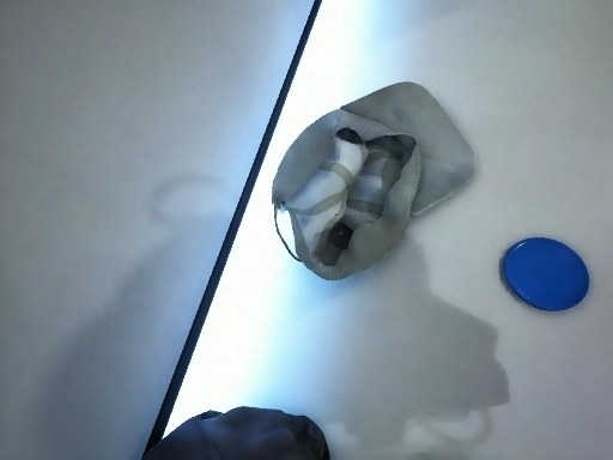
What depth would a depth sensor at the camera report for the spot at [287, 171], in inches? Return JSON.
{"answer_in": 15.9}
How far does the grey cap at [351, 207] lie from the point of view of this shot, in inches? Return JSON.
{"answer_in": 16.8}
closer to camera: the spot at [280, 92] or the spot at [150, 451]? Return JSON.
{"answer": "spot at [150, 451]"}
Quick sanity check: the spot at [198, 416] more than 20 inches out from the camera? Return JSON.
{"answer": false}
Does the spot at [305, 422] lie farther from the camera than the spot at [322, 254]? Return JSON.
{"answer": false}
